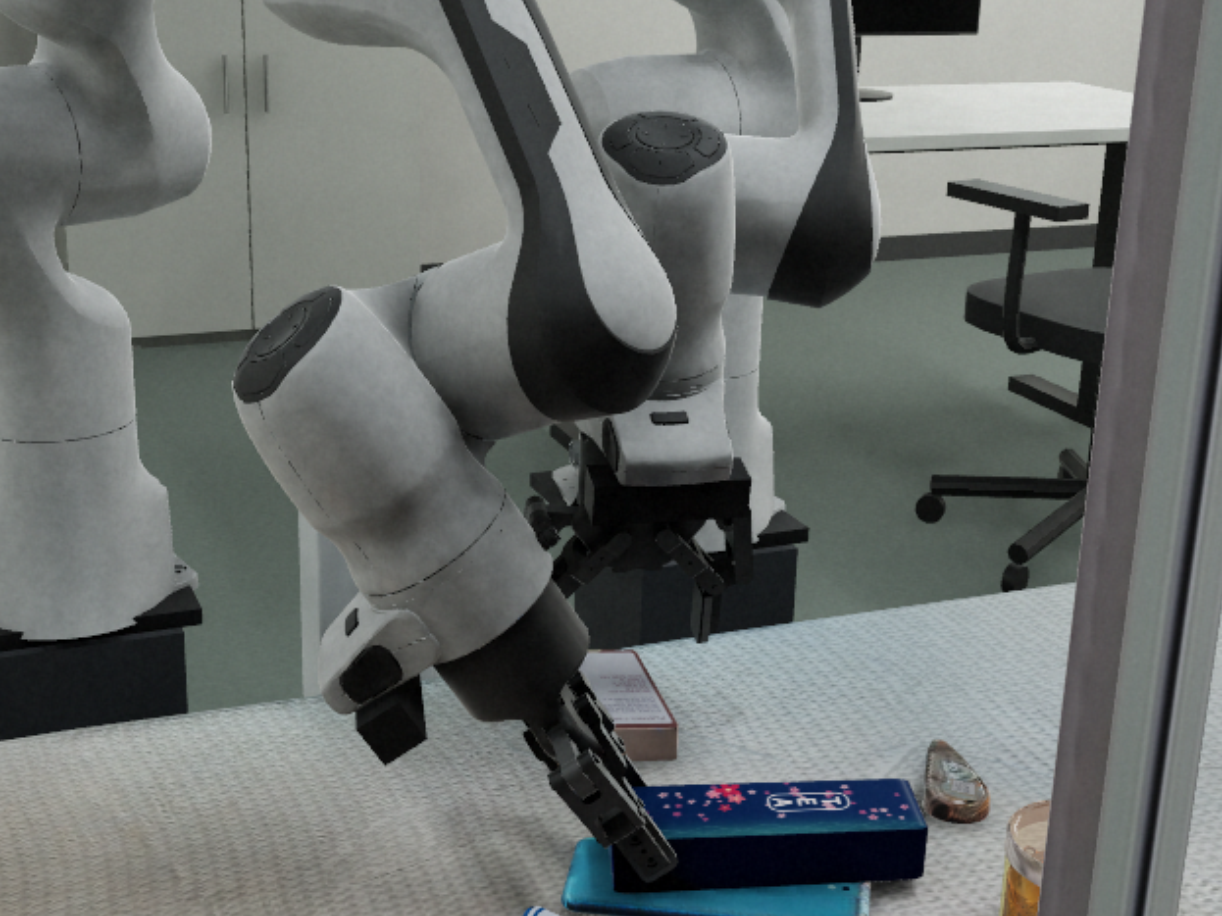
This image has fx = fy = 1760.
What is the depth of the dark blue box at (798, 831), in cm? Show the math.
True size ≈ 14.2 cm
Endpoints: (665, 838), (927, 826)
Apparent size = √((927 − 665)² + (838 − 826)²) = 262 px
Depth = focal length × true size ÷ apparent size = 1760 × 14.2 ÷ 262 = 95.4 cm
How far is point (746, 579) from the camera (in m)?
1.099
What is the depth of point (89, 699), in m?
1.246
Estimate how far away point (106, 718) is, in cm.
125.6
